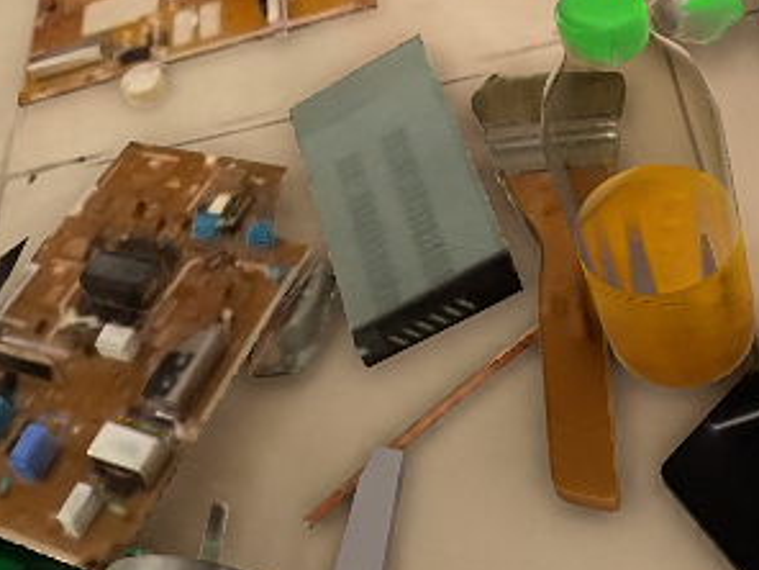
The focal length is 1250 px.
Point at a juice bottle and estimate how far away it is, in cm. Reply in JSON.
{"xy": [660, 209], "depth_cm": 44.8}
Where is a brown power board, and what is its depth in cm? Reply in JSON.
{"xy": [119, 288], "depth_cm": 62.1}
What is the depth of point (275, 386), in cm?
61.1
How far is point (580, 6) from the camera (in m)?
0.42
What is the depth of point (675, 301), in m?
0.49
